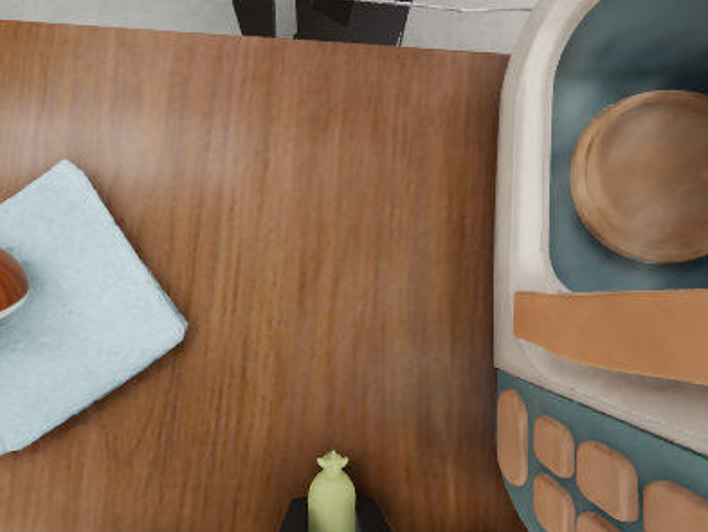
[INFO] the spot at pixel (9, 448) camera range (cm): 14.1
[INFO] the spot at pixel (523, 69) farther than the spot at pixel (550, 496) by (cm): 3.5
[INFO] dist the spot at pixel (523, 69) to the spot at pixel (65, 300) (cm): 24.2
[INFO] depth to the spot at pixel (505, 458) (cm): 16.6
[INFO] line length the spot at pixel (550, 496) to the spot at pixel (505, 458) (cm): 2.9
